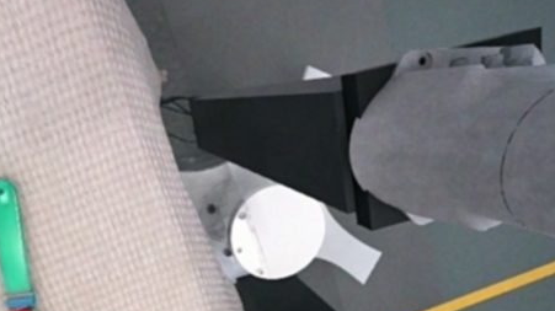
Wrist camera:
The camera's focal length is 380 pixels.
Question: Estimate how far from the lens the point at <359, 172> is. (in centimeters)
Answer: ~45 cm.

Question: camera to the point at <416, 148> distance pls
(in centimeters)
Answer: ~39 cm.

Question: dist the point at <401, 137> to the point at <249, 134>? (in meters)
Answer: ~0.34 m.

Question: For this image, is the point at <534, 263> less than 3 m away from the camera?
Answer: Yes.

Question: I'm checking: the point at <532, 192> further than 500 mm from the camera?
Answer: No.

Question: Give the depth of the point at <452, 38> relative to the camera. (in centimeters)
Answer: ~140 cm.

